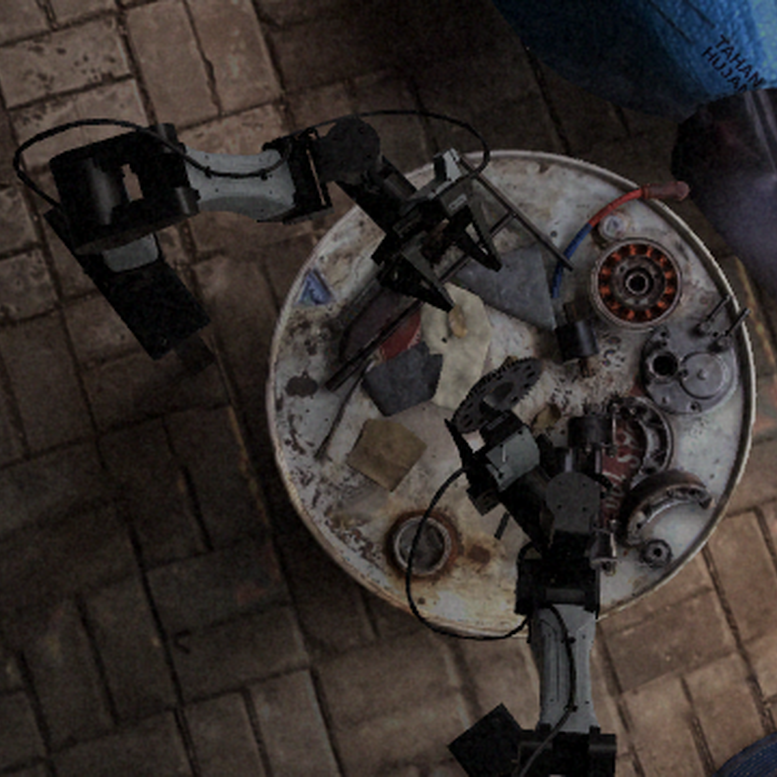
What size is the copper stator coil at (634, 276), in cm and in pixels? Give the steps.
Actual size ≈ 11.0 cm
Opposite edges: (634, 237), (634, 331)
Size in pixels = 331 - 237 = 94 px
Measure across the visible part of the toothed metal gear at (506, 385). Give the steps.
Actual size ≈ 11.6 cm
Opposite edges: (454, 425), (540, 360)
Size in pixels = √((540 - 454)² + (425 - 360)²) = 108 px
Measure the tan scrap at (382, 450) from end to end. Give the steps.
Actual size ≈ 7.3 cm
Opposite edges: (358, 434), (412, 470)
Size in pixels = √((412 - 358)² + (470 - 434)²) = 65 px
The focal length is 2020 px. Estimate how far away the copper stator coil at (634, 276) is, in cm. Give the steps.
Distance from the camera = focal length × actual size / size in pixels = 2020 × 11.0 / 94 = 236.4 cm
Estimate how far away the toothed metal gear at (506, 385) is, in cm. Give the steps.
Distance from the camera = focal length × actual size / size in pixels = 2020 × 11.6 / 108 = 217.0 cm
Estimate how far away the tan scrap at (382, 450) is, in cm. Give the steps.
Distance from the camera = focal length × actual size / size in pixels = 2020 × 7.3 / 65 = 226.9 cm
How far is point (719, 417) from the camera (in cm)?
237.9
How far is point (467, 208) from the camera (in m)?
2.152
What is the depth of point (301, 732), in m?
3.142
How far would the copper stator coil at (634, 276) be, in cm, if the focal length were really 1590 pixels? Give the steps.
Distance from the camera = focal length × actual size / size in pixels = 1590 × 11.0 / 94 = 186.1 cm
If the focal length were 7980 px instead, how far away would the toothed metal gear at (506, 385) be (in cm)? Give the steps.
Distance from the camera = focal length × actual size / size in pixels = 7980 × 11.6 / 108 = 857.1 cm
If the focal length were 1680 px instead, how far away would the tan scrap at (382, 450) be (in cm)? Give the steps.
Distance from the camera = focal length × actual size / size in pixels = 1680 × 7.3 / 65 = 188.7 cm
